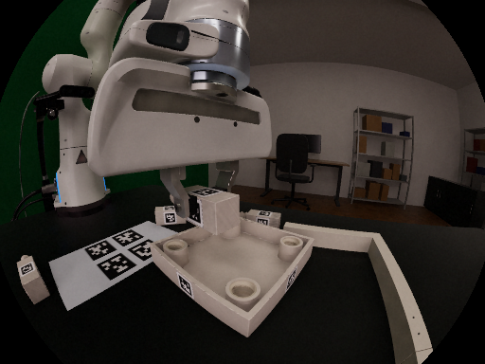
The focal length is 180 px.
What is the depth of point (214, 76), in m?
0.119
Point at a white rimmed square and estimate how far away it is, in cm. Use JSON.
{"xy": [229, 267], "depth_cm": 20.4}
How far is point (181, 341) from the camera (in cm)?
9.9
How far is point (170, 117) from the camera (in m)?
0.110
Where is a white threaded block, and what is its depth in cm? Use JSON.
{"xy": [226, 206], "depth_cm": 14.6}
